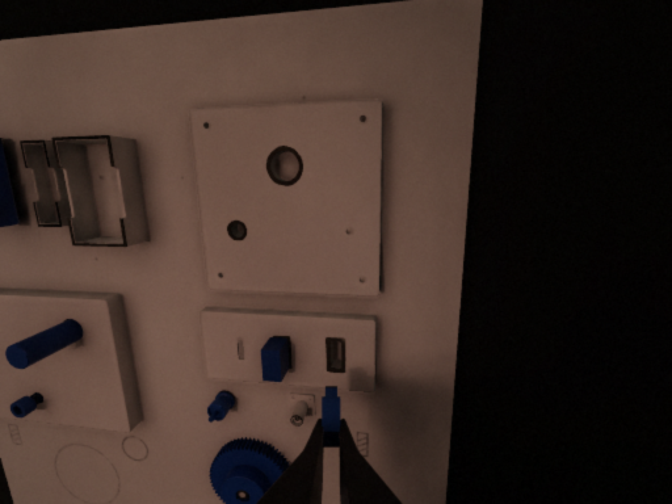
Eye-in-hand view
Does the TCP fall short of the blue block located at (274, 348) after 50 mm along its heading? No
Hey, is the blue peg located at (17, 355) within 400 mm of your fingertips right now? Yes
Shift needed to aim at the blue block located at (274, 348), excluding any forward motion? Left 35 mm and up 32 mm
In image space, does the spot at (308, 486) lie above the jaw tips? No
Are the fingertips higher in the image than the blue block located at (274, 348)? No
